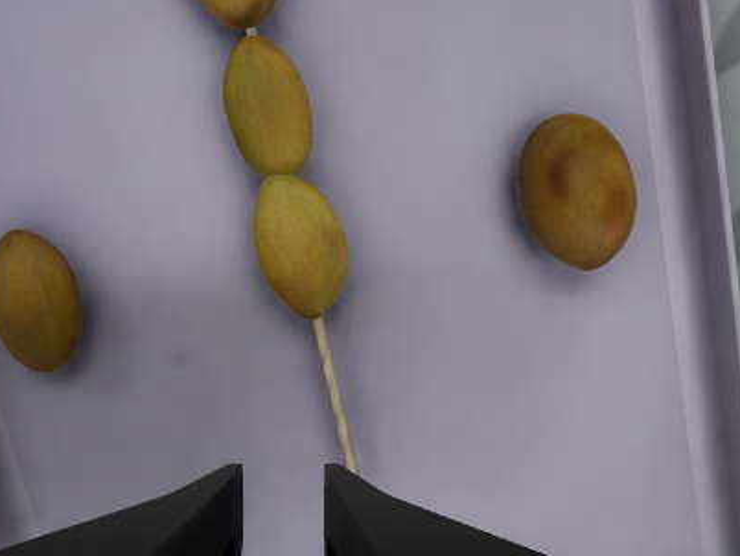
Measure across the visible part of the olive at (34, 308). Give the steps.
Real span ≈ 3.6 cm
Edges: (34, 231), (34, 370)
Span in pixels = 370 - 231 = 139 px
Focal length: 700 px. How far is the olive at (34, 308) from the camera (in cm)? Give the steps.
Depth = focal length · real span / span in pixels = 700 · 3.6 / 139 = 18.1 cm
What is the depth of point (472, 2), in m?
0.184
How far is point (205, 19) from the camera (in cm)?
18.4
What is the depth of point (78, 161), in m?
0.190
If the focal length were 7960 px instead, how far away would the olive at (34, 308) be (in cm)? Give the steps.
Depth = focal length · real span / span in pixels = 7960 · 3.6 / 139 = 206.2 cm
